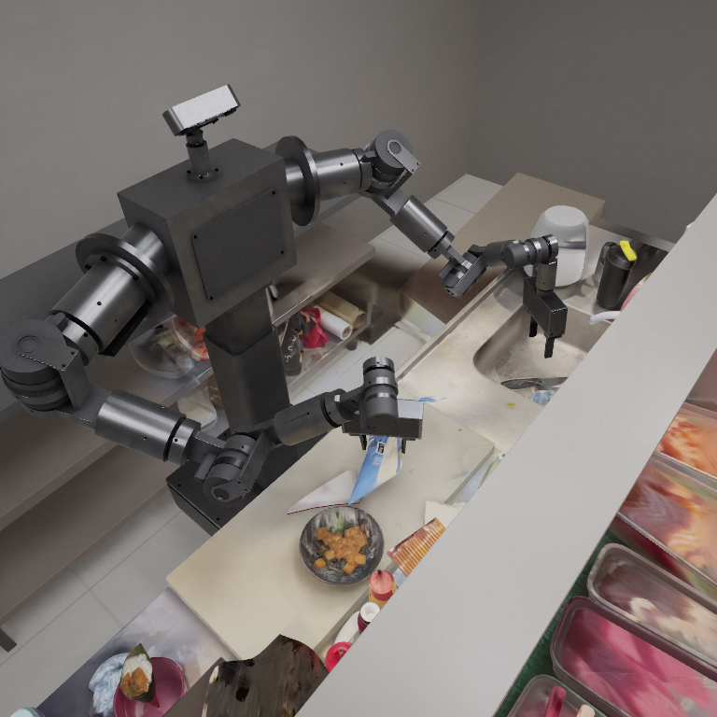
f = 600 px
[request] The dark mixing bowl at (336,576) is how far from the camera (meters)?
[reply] About 1.22 m.
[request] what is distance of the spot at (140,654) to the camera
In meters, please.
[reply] I'd estimate 1.06 m.
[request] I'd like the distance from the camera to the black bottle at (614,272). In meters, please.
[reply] That's 1.77 m.
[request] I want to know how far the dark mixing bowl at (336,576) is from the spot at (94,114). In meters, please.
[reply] The distance is about 1.79 m.
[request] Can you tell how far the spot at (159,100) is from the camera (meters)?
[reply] Roughly 2.26 m.
